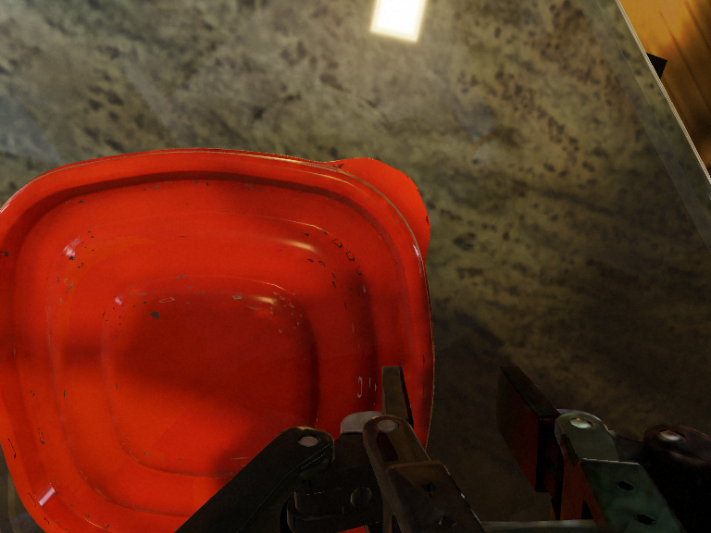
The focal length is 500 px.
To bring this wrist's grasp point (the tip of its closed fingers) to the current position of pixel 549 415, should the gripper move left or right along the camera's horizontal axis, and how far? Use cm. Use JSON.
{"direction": "right", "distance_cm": 1.9}

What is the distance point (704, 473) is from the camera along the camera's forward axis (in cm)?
10.4

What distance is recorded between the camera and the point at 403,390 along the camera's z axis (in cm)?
14.3

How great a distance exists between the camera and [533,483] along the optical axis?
0.13 metres

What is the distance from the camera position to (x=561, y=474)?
0.12m

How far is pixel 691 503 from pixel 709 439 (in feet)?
0.05

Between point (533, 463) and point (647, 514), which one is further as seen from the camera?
point (533, 463)

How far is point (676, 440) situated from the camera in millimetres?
111

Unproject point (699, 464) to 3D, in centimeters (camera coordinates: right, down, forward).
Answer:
(7.2, 4.2, 10.4)

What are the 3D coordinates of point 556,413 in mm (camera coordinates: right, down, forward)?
(52, 38, 129)

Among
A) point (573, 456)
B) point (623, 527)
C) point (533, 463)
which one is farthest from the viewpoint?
point (533, 463)

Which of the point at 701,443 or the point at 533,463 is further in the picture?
the point at 533,463

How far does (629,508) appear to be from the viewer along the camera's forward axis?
0.08 meters

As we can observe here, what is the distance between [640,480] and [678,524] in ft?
0.04

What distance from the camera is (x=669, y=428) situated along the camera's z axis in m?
0.12

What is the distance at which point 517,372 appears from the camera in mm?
156

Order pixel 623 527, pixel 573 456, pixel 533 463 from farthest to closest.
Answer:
pixel 533 463
pixel 573 456
pixel 623 527

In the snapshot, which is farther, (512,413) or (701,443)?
(512,413)

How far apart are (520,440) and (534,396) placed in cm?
1.3

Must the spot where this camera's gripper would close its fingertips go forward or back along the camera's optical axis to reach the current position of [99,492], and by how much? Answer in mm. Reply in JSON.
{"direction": "forward", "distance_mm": 22}

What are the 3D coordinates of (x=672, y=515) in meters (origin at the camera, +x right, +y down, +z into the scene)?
(0.052, 0.041, 0.081)

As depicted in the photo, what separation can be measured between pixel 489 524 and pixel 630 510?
0.02 metres

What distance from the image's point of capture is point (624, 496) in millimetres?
87

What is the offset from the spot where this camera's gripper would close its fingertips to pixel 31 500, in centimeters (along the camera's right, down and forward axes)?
(-14.9, 4.3, 1.5)

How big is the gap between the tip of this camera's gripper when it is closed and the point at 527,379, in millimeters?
28
